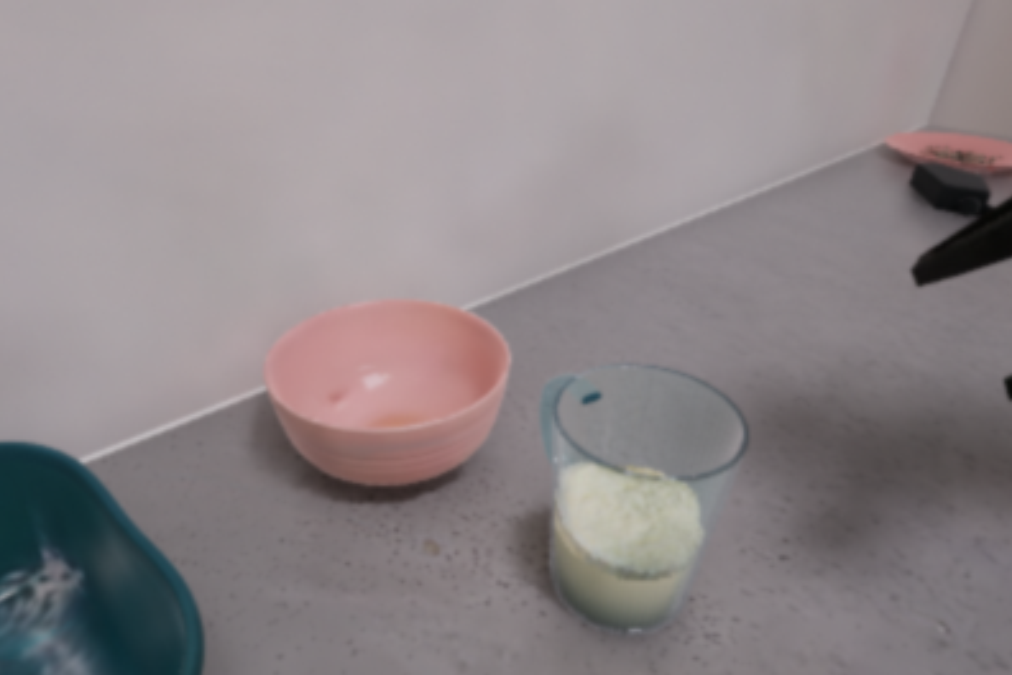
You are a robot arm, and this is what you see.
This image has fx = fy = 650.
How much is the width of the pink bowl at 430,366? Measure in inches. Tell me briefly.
The pink bowl at 430,366: about 5.2 inches.
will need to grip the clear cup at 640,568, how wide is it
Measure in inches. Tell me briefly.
About 2.9 inches.
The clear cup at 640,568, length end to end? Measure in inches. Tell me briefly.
That's around 5.0 inches.
